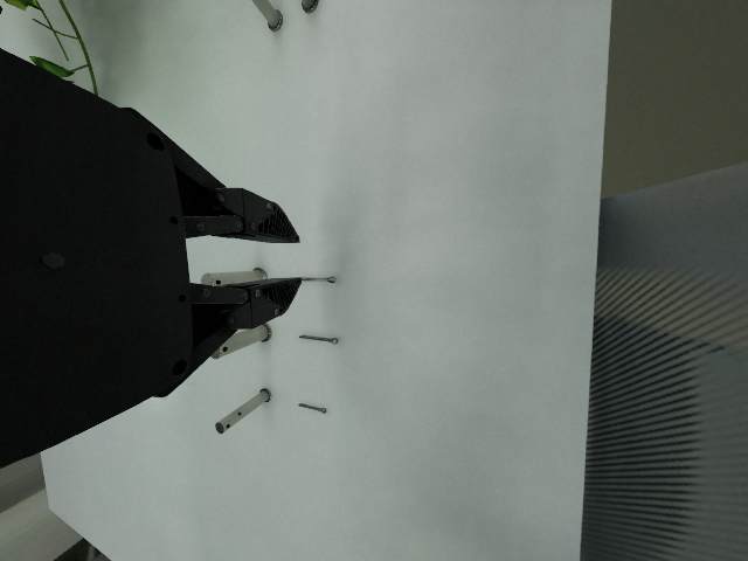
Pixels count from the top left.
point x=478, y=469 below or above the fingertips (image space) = Below
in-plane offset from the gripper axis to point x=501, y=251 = Right 18.6 centimetres, up 1.3 centimetres
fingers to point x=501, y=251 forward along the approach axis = 1.1 centimetres
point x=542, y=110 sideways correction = Right 20.8 centimetres
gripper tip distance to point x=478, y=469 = 26.4 centimetres
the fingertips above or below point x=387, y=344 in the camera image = Above
